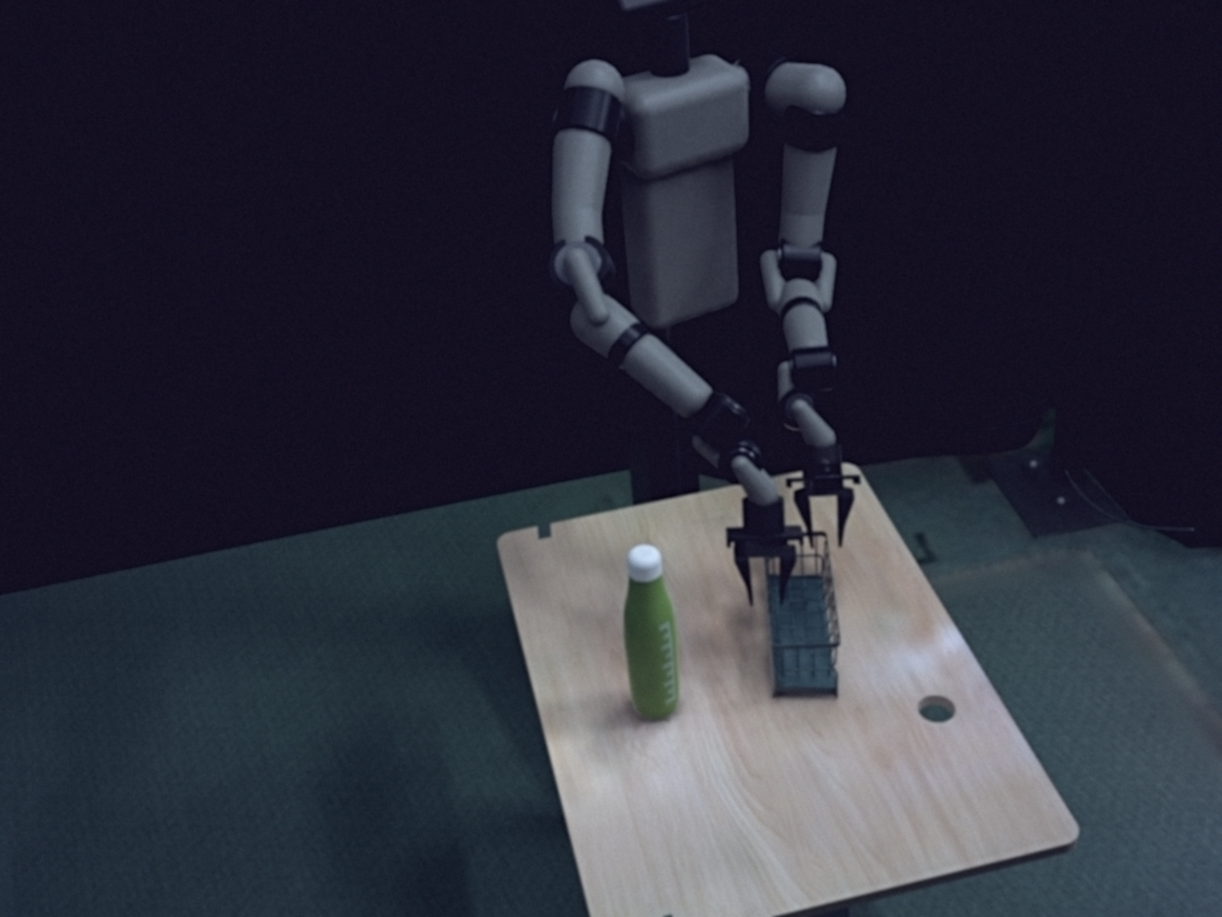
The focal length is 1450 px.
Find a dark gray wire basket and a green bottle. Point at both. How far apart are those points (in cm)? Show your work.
Dark gray wire basket: at (812, 663), depth: about 196.6 cm
Green bottle: at (661, 664), depth: about 188.3 cm
Difference across the image: about 21.0 cm
Depth difference = 196.6 - 188.3 = 8.3 cm
Total distance = sqrt(difference across the image^2 + depth difference^2) = sqrt(21.0^2 + 8.3^2) = 22.6 cm
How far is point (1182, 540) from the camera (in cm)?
314.4
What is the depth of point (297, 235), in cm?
302.5
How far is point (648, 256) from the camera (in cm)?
226.0
